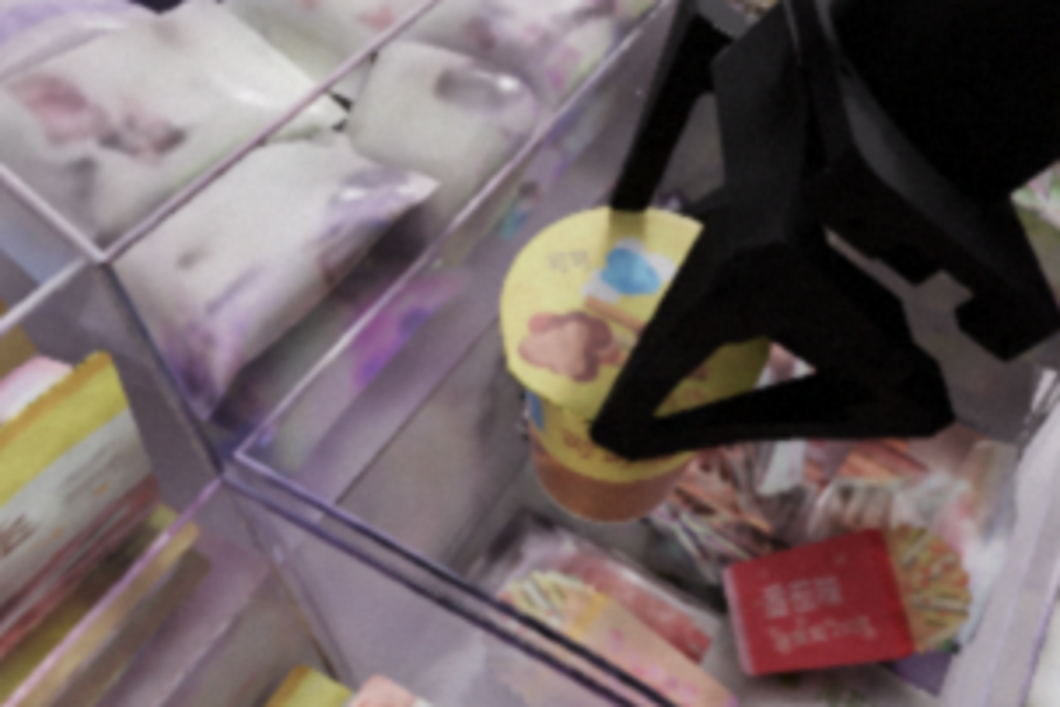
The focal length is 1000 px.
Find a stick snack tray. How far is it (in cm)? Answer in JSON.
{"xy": [886, 589], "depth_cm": 44.9}
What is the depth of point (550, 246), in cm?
26.4
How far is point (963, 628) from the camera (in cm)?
46.4
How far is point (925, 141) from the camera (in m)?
0.189
